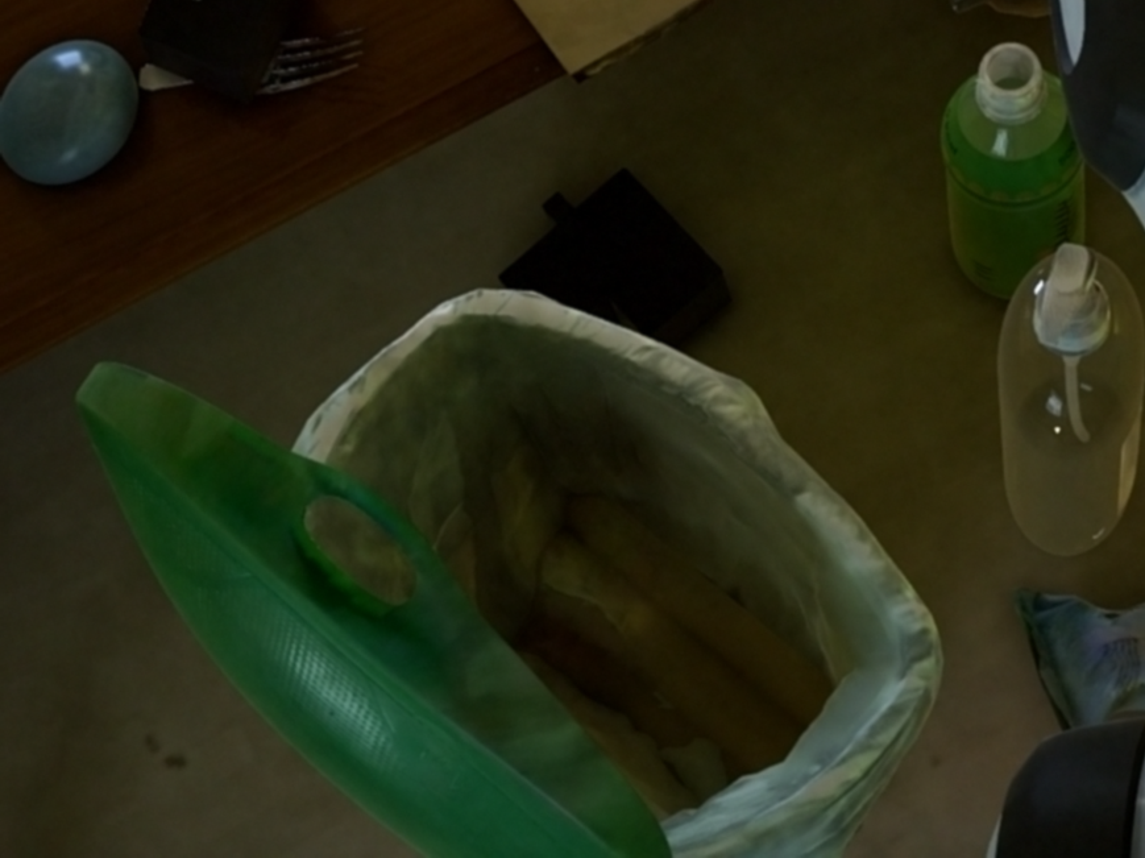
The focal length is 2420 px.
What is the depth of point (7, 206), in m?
1.163
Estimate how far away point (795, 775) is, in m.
0.961
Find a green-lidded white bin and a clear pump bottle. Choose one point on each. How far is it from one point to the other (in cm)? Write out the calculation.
Green-lidded white bin: at (320, 639), depth ≈ 79.4 cm
Clear pump bottle: at (1075, 401), depth ≈ 101.6 cm
Offset in the image plane ≈ 29.0 cm
Depth offset = 101.6 - 79.4 = 22.2 cm
Straight-line distance = √(offset in the image plane² + depth offset²) = √(29.0² + 22.2²) = 36.5 cm
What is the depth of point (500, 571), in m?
1.178
